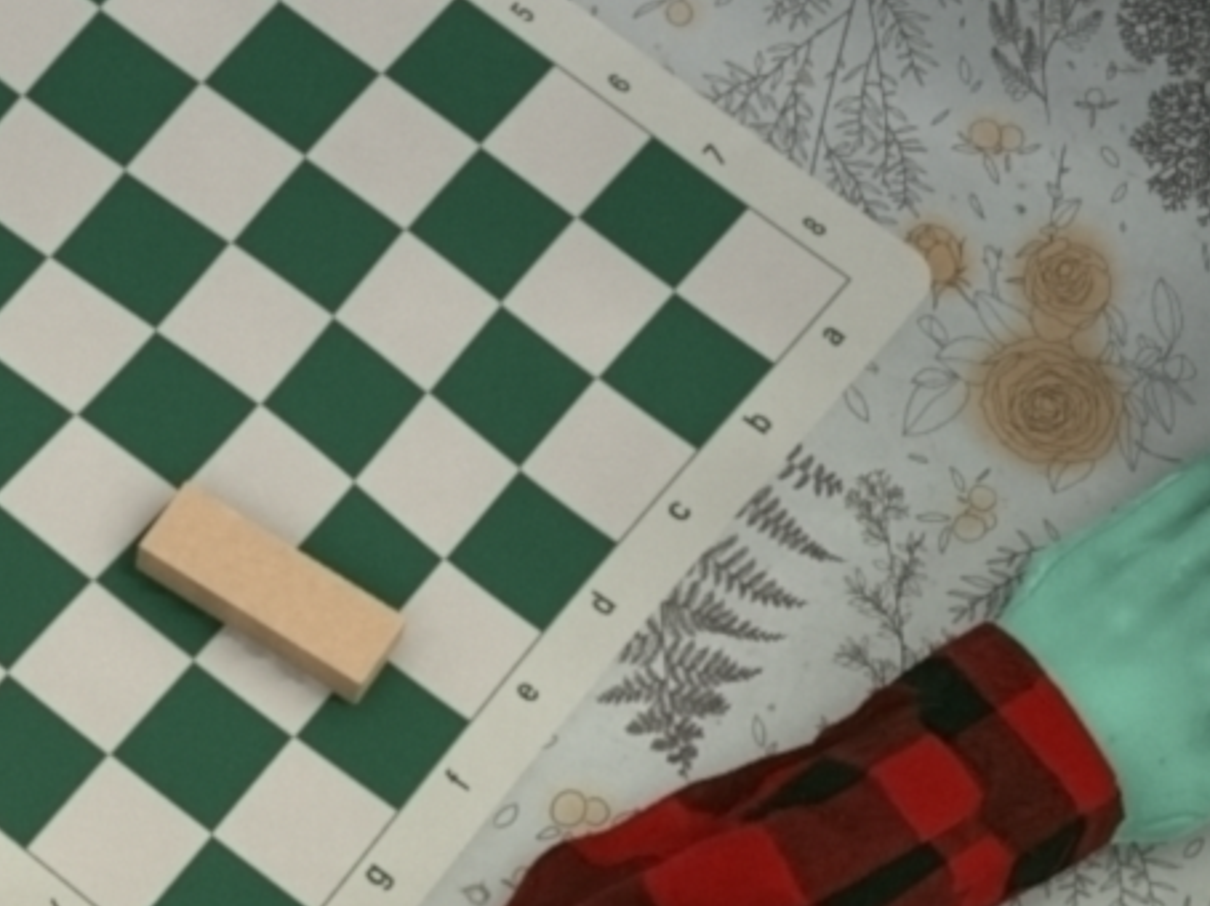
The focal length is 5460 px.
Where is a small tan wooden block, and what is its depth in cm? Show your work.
Pixel: (307, 627)
Endpoints: (157, 521), (384, 663)
Apparent span = √((384 - 157)² + (663 - 521)²) = 268 px
True span ≈ 7.6 cm
Depth = focal length × true span / apparent span = 5460 × 7.6 / 268 = 154.8 cm
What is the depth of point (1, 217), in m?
1.60
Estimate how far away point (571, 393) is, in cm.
159.3
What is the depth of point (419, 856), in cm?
153.4
